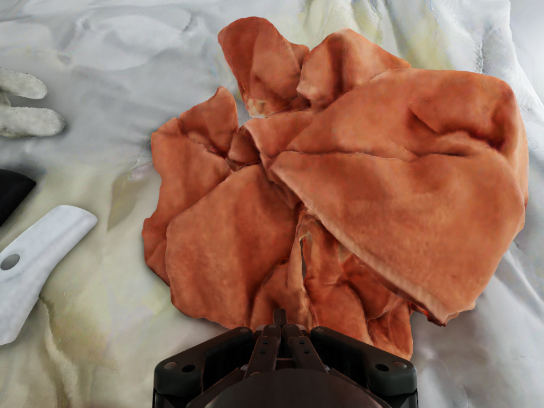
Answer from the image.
Looking down from my wrist, is the white teddy bear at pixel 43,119 off to my left? (Y/N) Answer: Y.
Fingertips: closer than 0.3 metres to the white remote at pixel 30,250? (Y/N) Answer: Y.
What's the depth to the white teddy bear? (Unit: meters) Answer: 0.281 metres.
Using the camera on my hand, how far up or down is the white teddy bear from where I point? (Unit: meters) Answer: Up 0.219 metres.
